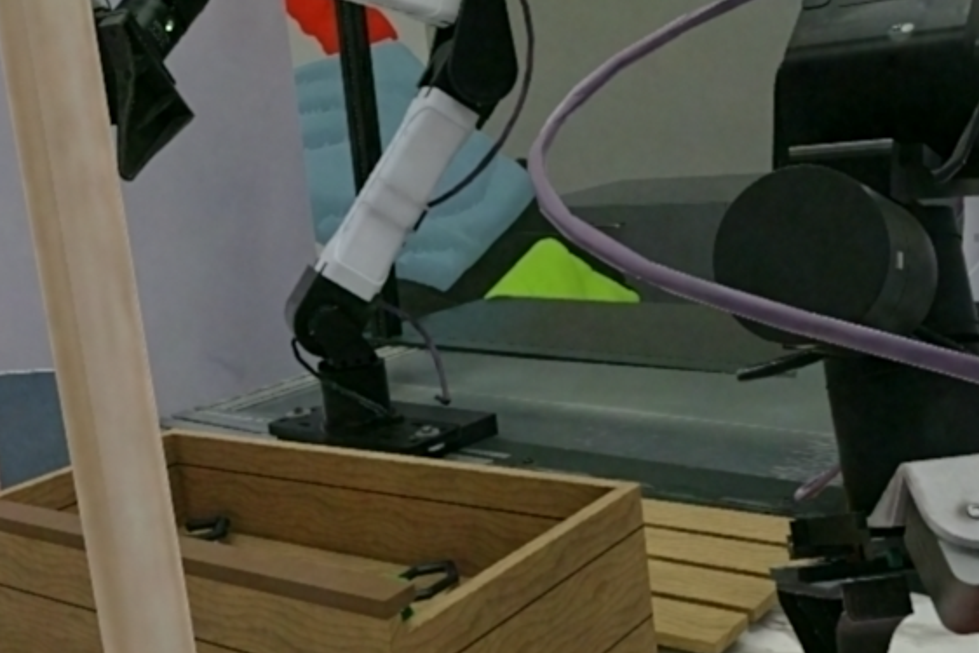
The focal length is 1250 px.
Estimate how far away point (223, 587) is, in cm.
52.9
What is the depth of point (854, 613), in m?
0.398
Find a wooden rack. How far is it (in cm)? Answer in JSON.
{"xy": [105, 401], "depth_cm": 32.2}
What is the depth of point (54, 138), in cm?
31.1
